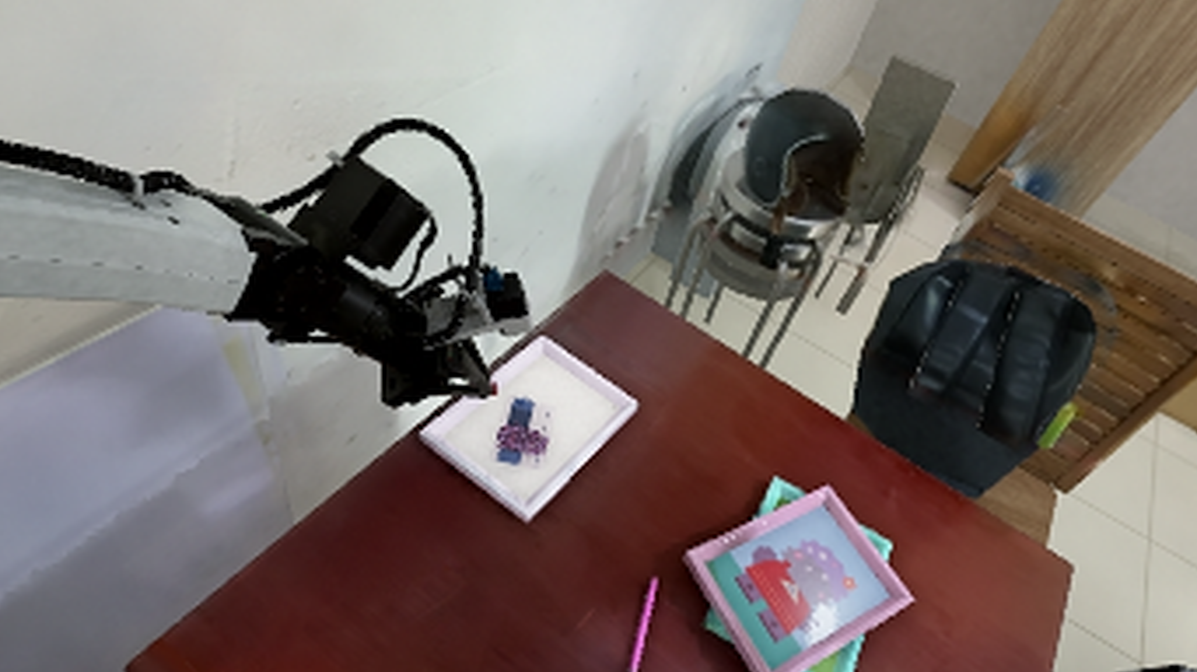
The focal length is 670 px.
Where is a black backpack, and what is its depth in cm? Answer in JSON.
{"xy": [971, 418], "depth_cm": 113.3}
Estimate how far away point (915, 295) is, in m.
1.06
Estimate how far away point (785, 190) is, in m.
1.38
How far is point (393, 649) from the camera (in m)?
0.54
